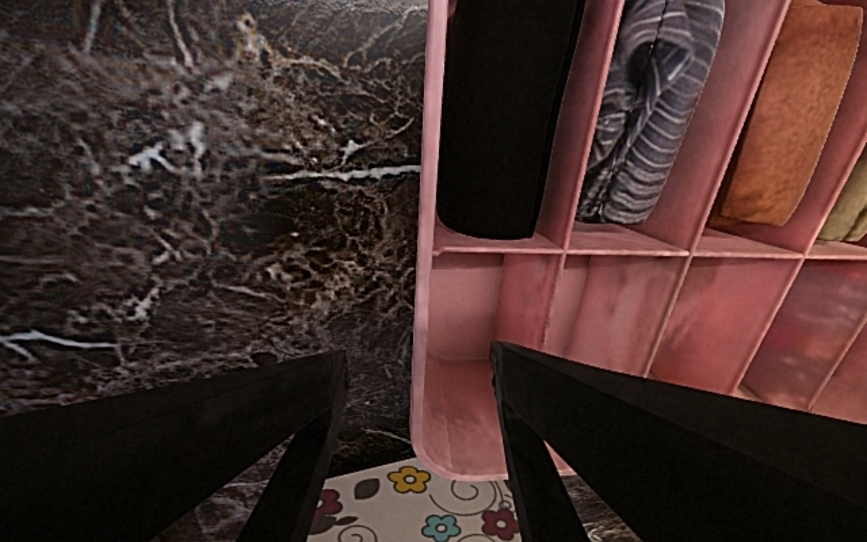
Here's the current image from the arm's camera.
Input: How far across, left or right, is the surface at (x=797, y=60) from the jaws? (in mm) Tell me briefly.
Output: It's 144 millimeters right.
Input: Looking at this photo, what's the depth of the surface at (x=797, y=60)? (in mm) Tell me briefly.
Output: 122 millimeters, roughly.
Input: How far sideways must you move the gripper to be aligned with the surface at (x=831, y=306)? (in mm) Tell me briefly.
Output: 232 millimeters right or so.
Input: How far to the left or right of where the gripper is pointing is the surface at (x=145, y=71)? (in mm) Tell me briefly.
Output: Maybe 134 millimeters left.
Input: How much more forward travel do the fingers need to be level with the surface at (x=831, y=306)? (in mm) Tell me briefly.
Output: The surface at (x=831, y=306) is 104 millimeters ahead.
Input: Robot, how far up or down in your own frame do you need to shift to line up with the surface at (x=797, y=60)? (in mm) Tell me briefly.
Output: That's 93 millimeters up, gripper frame.
